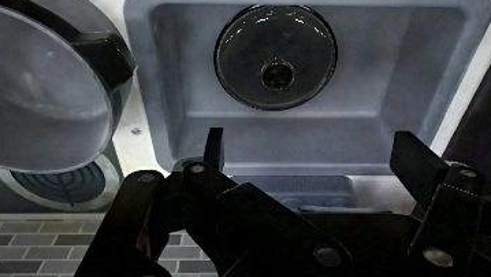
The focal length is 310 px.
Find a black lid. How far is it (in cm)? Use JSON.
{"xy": [255, 66], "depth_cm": 29.8}
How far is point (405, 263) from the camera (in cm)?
7.6
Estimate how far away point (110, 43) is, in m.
0.165
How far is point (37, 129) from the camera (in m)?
0.244
